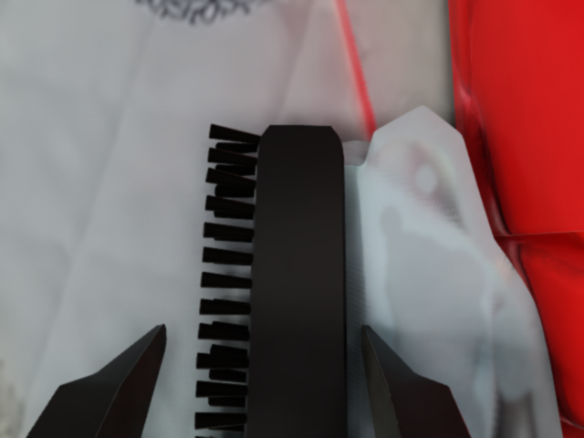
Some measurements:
The estimated depth of the black cleaning brush at (281,259) from the camera is 5.3 inches.
The z-distance from the camera to point (474,170) is 5.6 inches.
The black cleaning brush at (281,259) lies at a distance from point (499,318) of about 2.1 inches.
The distance between the lens and point (326,188) is 5.4 inches.
Taking depth into account, point (326,188) and point (275,419) are 2.3 inches apart.
Point (499,318) appears at a camera distance of 4.8 inches.
The z-distance from the camera to point (256,409) is 5.0 inches.
The Euclidean distance from point (471,192) to point (256,409) measures 2.9 inches.
